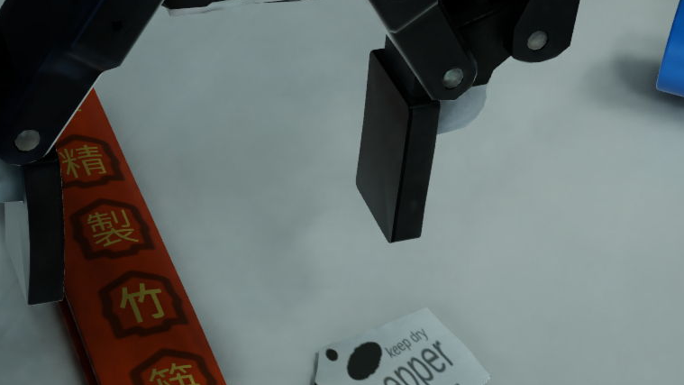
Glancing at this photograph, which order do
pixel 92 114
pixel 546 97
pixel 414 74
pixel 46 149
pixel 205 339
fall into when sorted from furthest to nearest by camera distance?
pixel 546 97
pixel 92 114
pixel 205 339
pixel 414 74
pixel 46 149

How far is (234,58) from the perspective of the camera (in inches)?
20.10

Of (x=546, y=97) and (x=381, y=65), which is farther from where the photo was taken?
(x=546, y=97)

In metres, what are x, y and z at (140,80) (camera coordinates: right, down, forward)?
(-0.056, -0.031, 0.497)

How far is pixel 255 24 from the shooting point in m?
0.53

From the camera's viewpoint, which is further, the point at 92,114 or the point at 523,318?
the point at 92,114

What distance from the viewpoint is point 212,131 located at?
482 millimetres

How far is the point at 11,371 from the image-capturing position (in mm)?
402

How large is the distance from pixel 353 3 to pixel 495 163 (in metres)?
0.08

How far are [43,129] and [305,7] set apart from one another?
0.21 m

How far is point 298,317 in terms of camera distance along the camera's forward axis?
0.43 m

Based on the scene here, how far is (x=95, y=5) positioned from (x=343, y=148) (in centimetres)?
17.2

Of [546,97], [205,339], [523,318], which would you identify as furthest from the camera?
[546,97]

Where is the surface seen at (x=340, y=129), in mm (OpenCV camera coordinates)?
(0, -17, 489)

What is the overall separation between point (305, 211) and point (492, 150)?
0.06 meters

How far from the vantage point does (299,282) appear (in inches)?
17.19

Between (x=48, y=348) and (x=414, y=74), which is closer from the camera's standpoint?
(x=414, y=74)

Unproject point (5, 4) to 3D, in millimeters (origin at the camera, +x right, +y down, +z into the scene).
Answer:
(-64, -36, 343)

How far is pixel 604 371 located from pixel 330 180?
92 mm

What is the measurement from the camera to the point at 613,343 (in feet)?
1.42

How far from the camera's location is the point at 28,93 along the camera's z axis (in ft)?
1.07

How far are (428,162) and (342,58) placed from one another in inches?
5.73

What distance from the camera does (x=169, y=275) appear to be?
1.378ft
